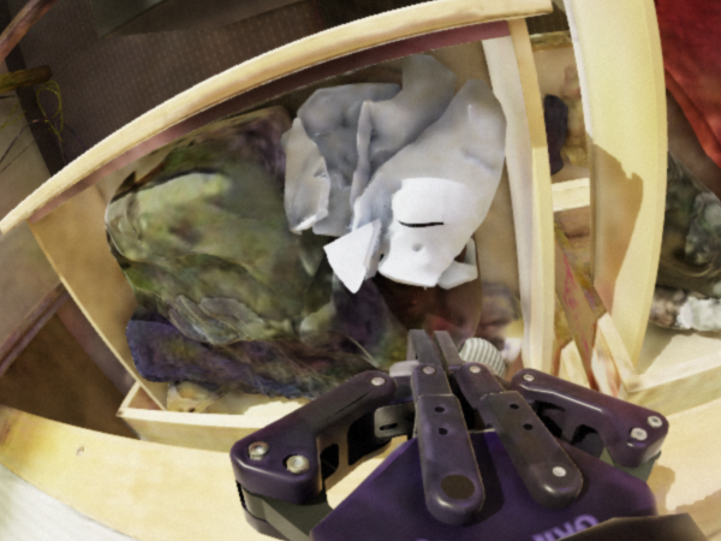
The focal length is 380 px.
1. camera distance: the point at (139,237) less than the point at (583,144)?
yes
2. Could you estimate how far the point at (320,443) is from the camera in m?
roughly 0.090 m
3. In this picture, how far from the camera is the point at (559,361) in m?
roughly 0.372 m
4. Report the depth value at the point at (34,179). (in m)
roughly 0.965 m
